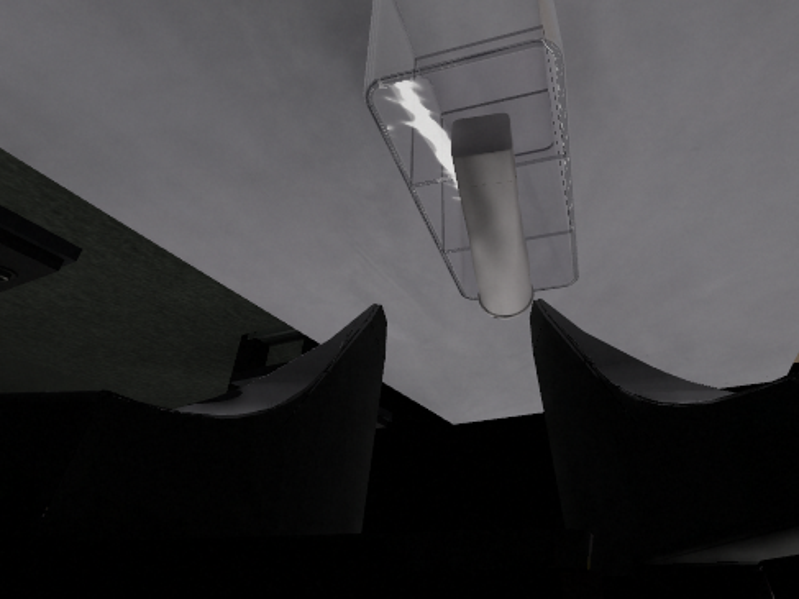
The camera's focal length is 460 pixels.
> Edge to edge, how wide is the white tube bottle at column 507, row 274? (Unit: m)
0.019 m
> camera to the white tube bottle at column 507, row 274 distance pls
(Unit: m)
0.177 m
